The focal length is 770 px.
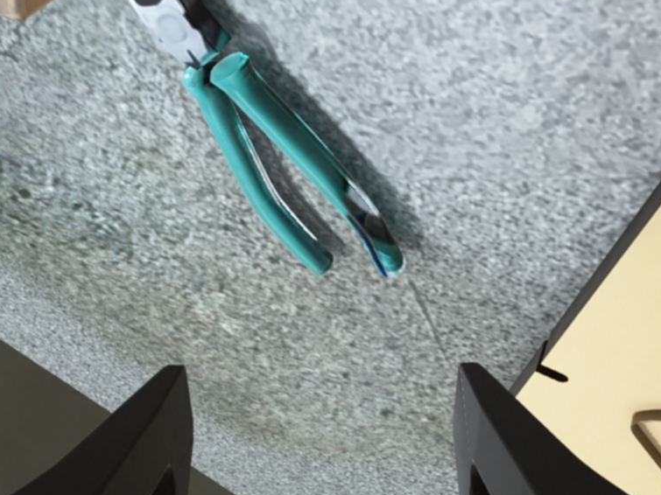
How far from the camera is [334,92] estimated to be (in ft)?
0.952

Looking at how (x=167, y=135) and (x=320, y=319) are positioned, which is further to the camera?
(x=320, y=319)

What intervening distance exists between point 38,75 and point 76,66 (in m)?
0.029

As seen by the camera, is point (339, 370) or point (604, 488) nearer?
point (604, 488)

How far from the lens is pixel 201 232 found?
0.402 metres

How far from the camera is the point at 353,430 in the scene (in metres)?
0.502

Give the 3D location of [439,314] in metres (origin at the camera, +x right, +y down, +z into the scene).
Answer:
(0.052, 0.032, 0.367)

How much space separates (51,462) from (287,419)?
2.186ft

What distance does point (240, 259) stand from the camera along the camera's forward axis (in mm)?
406

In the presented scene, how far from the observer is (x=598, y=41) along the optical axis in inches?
9.08

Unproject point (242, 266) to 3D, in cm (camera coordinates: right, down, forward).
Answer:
(-4.7, 1.0, 41.0)

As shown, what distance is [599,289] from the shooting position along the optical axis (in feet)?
0.923

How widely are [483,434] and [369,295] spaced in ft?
0.933

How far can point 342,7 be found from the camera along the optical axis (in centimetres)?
26.0

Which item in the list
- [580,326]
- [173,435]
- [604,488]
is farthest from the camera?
[580,326]

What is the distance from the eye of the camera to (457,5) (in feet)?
0.792

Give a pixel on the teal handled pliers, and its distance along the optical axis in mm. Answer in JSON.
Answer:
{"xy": [198, 38], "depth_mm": 279}

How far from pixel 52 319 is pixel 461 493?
1.697ft
